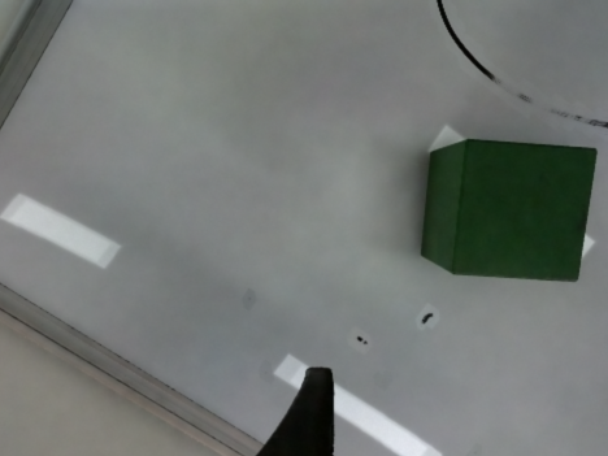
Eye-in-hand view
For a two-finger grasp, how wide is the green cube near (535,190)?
~6.5 cm
